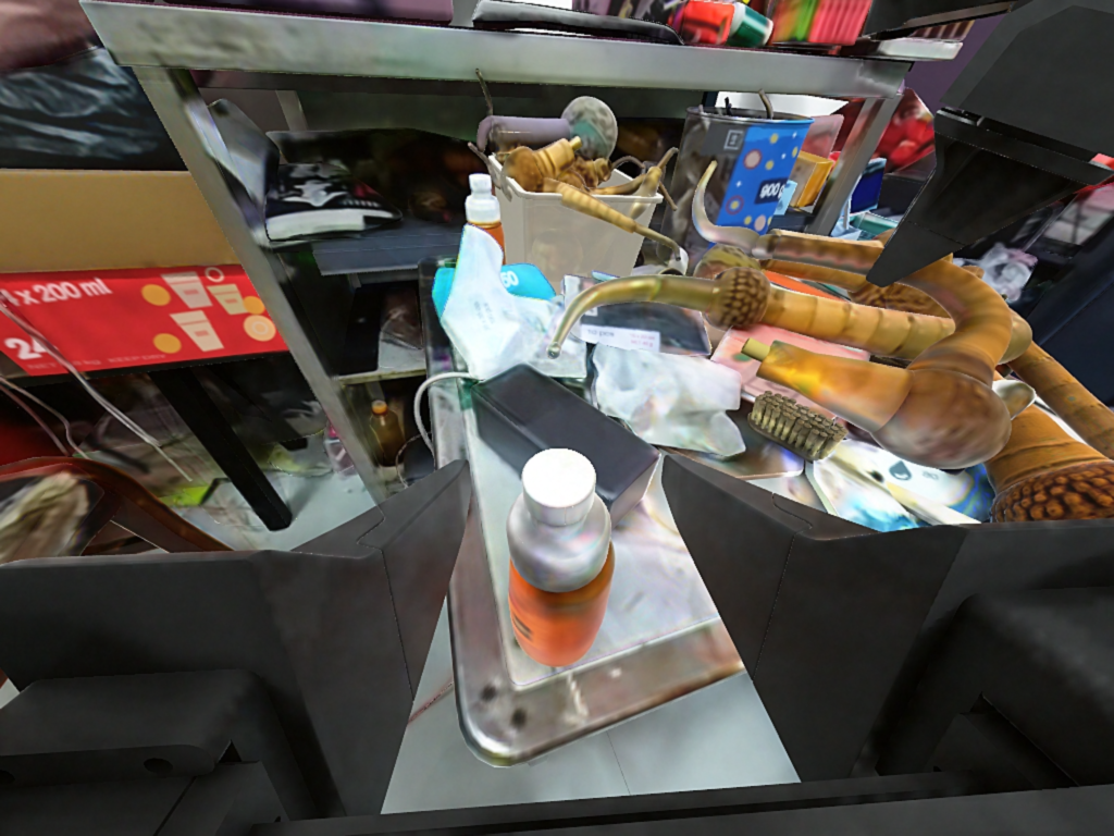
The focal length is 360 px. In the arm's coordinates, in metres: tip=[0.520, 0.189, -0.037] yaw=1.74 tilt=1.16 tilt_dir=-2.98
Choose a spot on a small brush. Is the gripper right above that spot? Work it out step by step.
Small brush: pixel (779, 421)
Going straight down, the gripper lands at: (561, 529)
Gap right in the picture ≈ 0.179 m
Gap up in the picture ≈ 0.122 m
Picture right, in the arm's axes = (cos(yaw), sin(yaw)) = (cos(1.74), sin(1.74)) = (-0.168, 0.986)
Picture up, in the arm's axes = (-sin(yaw), cos(yaw)) = (-0.986, -0.168)
Move = gap right * picture right + gap up * picture up = 0.179 * (-0.168, 0.986) + 0.122 * (-0.986, -0.168) = (-0.150, 0.156) m
New position = tip + move = (0.520, 0.189) + (-0.150, 0.156) = (0.370, 0.345) m
Distance to move = sqrt((-0.150)^2 + 0.156^2) = 0.216 m
Lined up (within 0.02 m)? 0.216 >= 0.02, so no
